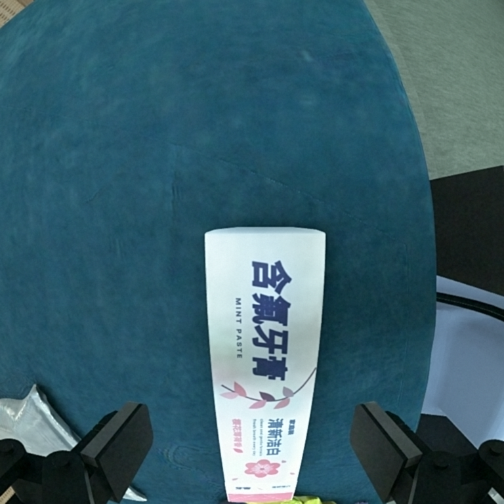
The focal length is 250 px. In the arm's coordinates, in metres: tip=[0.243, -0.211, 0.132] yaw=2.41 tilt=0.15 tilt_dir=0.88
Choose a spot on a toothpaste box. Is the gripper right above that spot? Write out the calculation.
Toothpaste box: pixel (270, 334)
Where the gripper would land: (251, 375)
Gap right in the picture ≈ 0.010 m
Gap up in the picture ≈ 0.024 m
Picture right, in the arm's axes = (cos(yaw), sin(yaw)) = (cos(2.41), sin(2.41)) = (-0.744, 0.668)
Picture up, in the arm's axes = (-sin(yaw), cos(yaw)) = (-0.668, -0.744)
Move = gap right × picture right + gap up × picture up = 0.010 × (-0.744, 0.668) + 0.024 × (-0.668, -0.744) = (-0.023, -0.011) m
New position = tip + move = (0.243, -0.211) + (-0.023, -0.011) = (0.220, -0.222) m
Length of the move = √((-0.023)² + (-0.011)²) = 0.025 m
Lined up (within 0.02 m)? 0.025 ≥ 0.02, so no
